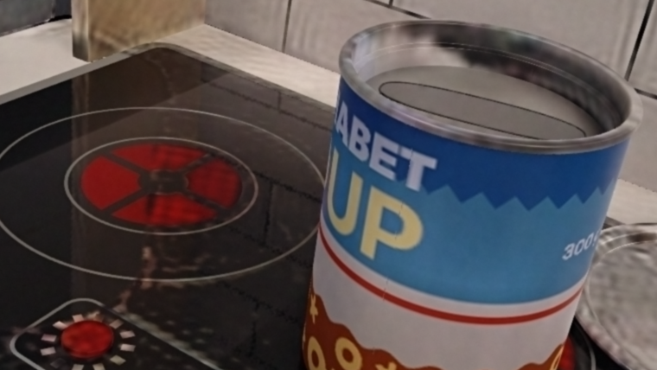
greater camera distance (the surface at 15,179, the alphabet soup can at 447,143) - The surface at 15,179
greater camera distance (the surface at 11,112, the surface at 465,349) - The surface at 11,112
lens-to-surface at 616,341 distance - 25 cm
